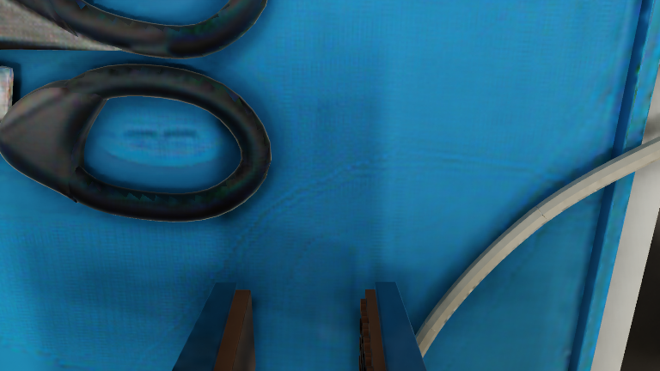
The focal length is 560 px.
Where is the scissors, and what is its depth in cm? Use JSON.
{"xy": [61, 107], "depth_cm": 10.4}
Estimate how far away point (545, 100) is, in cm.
11.0
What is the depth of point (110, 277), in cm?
12.7
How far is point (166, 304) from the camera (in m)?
0.13
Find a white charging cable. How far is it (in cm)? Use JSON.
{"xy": [476, 267], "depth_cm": 12.1}
